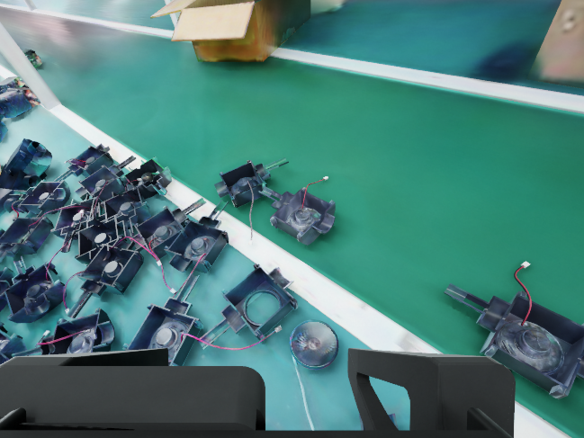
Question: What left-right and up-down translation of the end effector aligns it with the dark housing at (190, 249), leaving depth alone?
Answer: Left: 100 mm, up: 30 mm.

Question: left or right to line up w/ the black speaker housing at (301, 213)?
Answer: Right.

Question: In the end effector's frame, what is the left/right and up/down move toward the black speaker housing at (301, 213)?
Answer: Right: 52 mm, up: 79 mm.

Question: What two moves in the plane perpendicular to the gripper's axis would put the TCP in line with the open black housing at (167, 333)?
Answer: Left: 104 mm, down: 54 mm.

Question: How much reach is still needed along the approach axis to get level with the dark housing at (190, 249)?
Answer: 268 mm.

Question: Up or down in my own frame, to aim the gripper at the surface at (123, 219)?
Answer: Up.

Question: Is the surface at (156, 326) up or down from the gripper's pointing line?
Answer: Down.

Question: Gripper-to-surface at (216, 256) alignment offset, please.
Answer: Left: 62 mm, up: 21 mm.

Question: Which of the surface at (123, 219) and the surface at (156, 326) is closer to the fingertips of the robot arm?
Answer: The surface at (156, 326).

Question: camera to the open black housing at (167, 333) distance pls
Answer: 336 mm.

